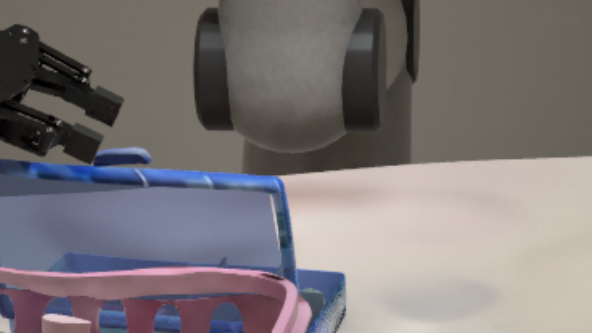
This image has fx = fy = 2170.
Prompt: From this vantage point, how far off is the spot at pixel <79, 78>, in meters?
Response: 1.28 m.

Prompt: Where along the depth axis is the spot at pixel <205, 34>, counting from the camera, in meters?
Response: 1.78 m.

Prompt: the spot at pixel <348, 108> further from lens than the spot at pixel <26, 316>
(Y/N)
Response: Y.

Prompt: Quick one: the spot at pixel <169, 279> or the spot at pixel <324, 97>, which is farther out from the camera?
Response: The spot at pixel <324, 97>.

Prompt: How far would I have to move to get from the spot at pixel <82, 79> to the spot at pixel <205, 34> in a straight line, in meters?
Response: 0.51 m.

